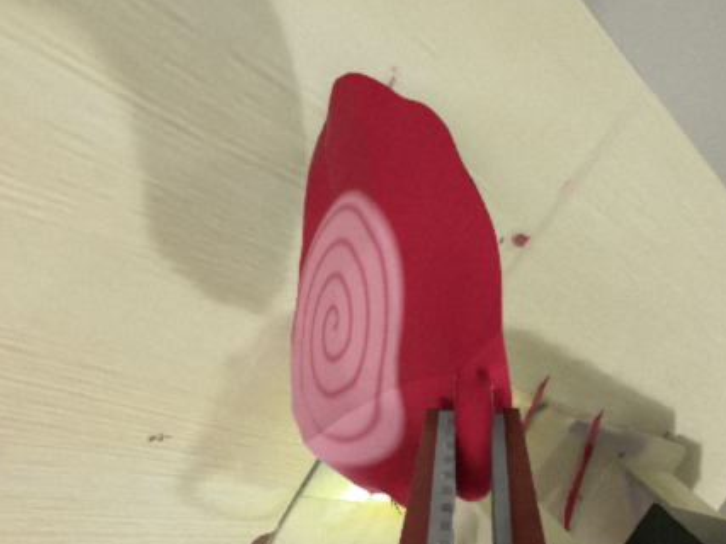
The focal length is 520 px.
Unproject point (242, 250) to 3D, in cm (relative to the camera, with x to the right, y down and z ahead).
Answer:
(-5.7, -1.0, 28.4)

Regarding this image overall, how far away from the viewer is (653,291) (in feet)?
1.387

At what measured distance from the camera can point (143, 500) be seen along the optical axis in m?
0.319

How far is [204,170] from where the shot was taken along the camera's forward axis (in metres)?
0.265

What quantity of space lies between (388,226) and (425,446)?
0.078m

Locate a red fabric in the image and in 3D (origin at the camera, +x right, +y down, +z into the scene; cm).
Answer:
(378, 266), at (0.6, -0.2, 17.1)

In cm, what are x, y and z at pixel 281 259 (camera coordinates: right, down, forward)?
(-4.0, -0.6, 29.3)

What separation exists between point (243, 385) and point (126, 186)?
0.121 m

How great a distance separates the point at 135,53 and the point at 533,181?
8.74 inches

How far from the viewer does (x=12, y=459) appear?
11.24 inches

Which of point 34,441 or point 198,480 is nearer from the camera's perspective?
point 34,441

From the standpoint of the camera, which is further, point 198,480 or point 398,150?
point 198,480

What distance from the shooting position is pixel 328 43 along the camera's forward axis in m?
0.261

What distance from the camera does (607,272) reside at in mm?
391

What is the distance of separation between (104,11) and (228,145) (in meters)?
0.064

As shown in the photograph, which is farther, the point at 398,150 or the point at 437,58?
the point at 437,58

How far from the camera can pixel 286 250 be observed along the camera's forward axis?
0.959ft

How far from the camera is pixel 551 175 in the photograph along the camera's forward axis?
0.335 metres
